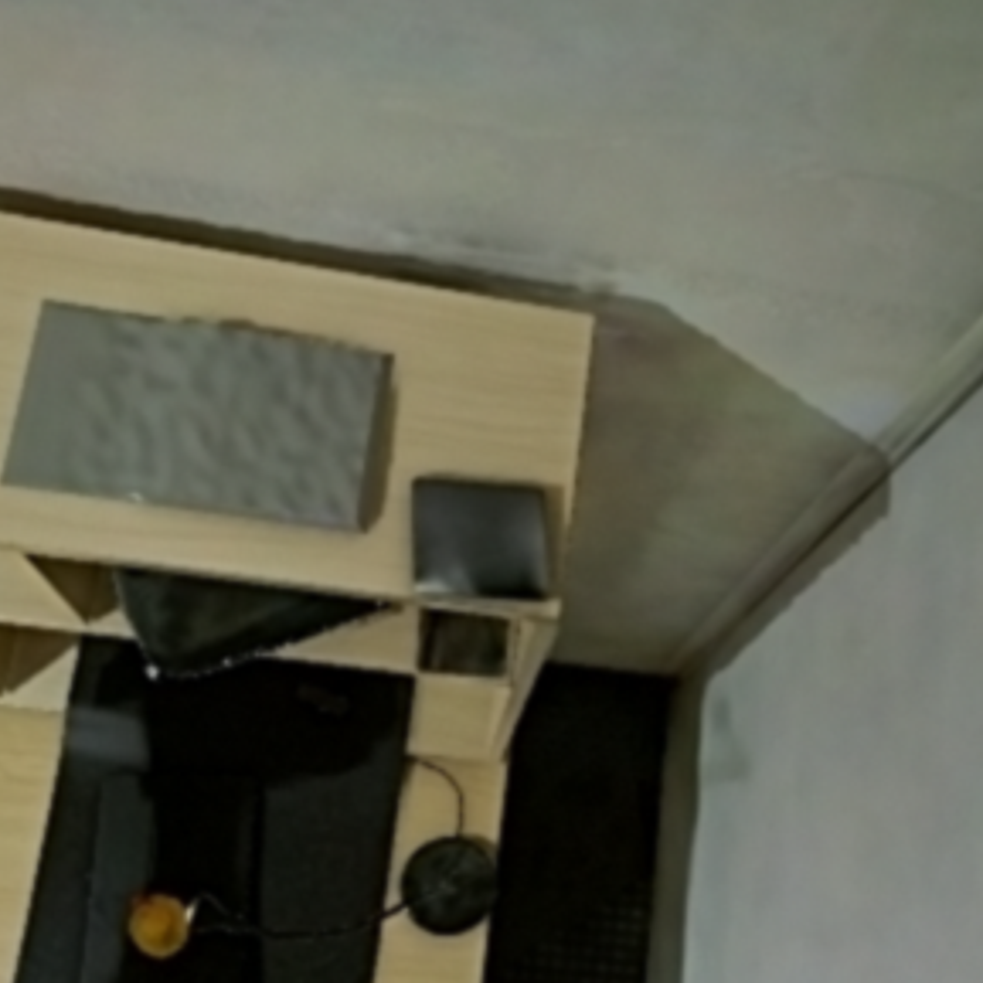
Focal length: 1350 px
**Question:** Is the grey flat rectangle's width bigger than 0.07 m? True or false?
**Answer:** true

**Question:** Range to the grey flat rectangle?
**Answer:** 0.99 m

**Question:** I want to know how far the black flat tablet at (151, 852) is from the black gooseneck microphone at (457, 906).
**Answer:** 0.37 m

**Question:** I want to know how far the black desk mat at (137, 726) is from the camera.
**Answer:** 1.64 m

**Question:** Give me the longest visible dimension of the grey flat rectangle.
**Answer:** 0.26 m

